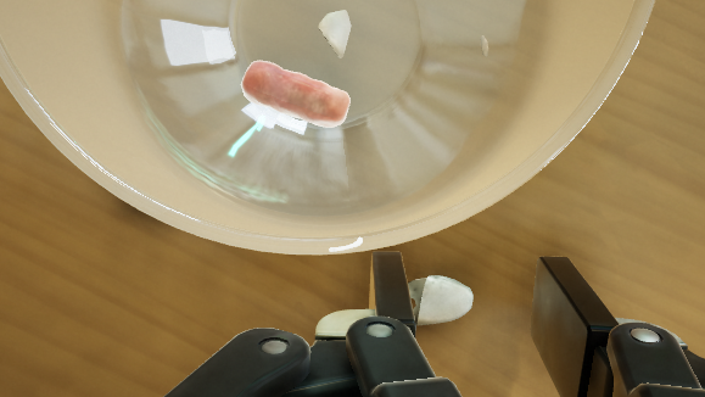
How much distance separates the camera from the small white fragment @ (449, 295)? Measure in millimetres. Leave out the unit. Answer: 177
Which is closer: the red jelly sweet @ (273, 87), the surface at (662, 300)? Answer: red jelly sweet @ (273, 87)
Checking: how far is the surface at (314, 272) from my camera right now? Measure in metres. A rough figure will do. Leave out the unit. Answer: 0.18
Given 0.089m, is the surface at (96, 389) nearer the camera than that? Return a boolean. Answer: false
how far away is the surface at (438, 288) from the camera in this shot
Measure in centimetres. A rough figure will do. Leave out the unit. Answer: 18
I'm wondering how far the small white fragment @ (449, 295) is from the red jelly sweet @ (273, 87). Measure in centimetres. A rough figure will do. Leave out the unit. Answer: 7
